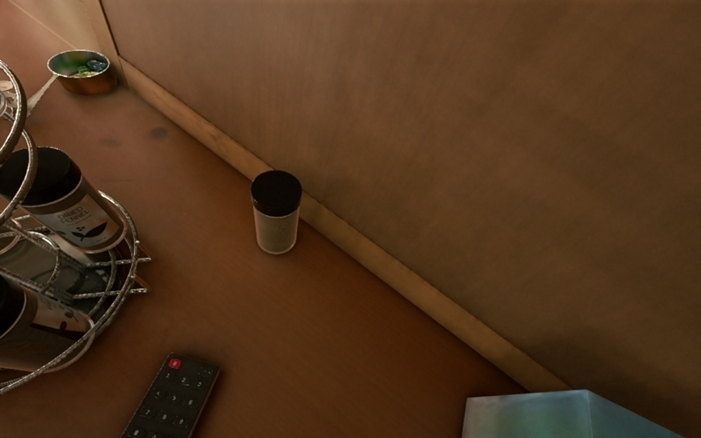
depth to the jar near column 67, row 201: 20.1 centimeters
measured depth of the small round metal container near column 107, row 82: 37.6 centimeters
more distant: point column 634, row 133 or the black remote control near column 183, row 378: The black remote control near column 183, row 378
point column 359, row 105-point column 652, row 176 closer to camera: Point column 652, row 176
